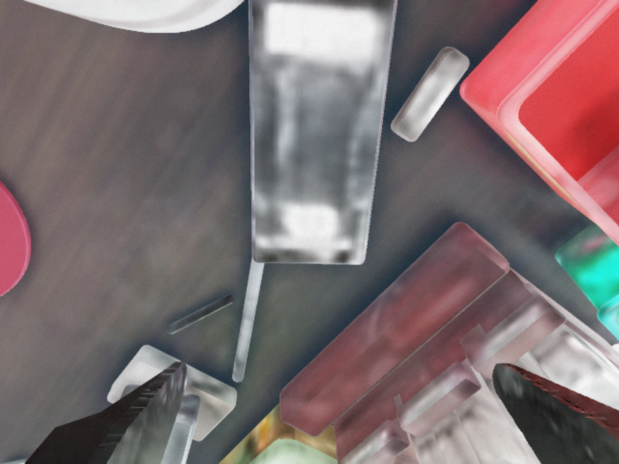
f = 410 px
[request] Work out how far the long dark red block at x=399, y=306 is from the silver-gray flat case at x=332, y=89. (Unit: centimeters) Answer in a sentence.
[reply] In the real scene, the long dark red block at x=399, y=306 and the silver-gray flat case at x=332, y=89 are separated by 10.9 cm, point to point.
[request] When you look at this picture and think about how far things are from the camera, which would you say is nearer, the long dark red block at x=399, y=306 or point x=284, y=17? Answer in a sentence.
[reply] Of the long dark red block at x=399, y=306 and point x=284, y=17, the camera is closer to point x=284, y=17.
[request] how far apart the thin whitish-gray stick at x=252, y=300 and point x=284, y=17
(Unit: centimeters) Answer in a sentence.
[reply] A straight line from the thin whitish-gray stick at x=252, y=300 to point x=284, y=17 would be 13.4 cm long.
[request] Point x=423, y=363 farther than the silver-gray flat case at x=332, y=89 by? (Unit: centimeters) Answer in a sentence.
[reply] Behind the silver-gray flat case at x=332, y=89, at a greater camera distance, sits point x=423, y=363, by 6.8 cm.
